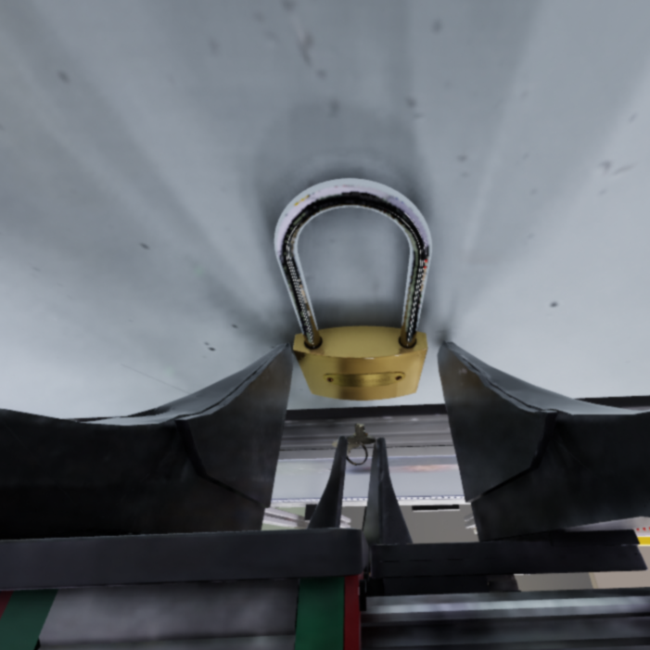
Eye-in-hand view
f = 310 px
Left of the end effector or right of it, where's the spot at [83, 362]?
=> Left
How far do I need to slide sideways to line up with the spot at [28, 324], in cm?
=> 14.6 cm left
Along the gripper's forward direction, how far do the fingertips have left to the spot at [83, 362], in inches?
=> 0.3 in
